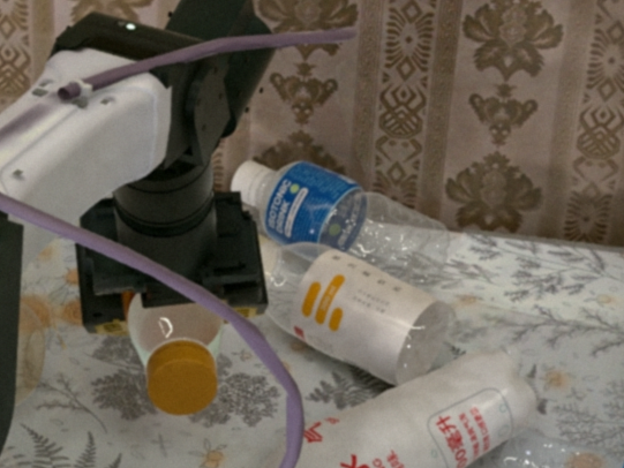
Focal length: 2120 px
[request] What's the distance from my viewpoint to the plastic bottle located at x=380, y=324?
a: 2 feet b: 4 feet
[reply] b
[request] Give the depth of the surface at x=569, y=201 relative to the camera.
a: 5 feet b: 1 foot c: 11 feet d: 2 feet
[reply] a
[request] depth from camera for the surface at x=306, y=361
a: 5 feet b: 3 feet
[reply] a
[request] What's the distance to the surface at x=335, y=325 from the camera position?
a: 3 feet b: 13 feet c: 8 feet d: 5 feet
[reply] d
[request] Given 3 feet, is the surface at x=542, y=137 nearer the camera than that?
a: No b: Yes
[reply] a
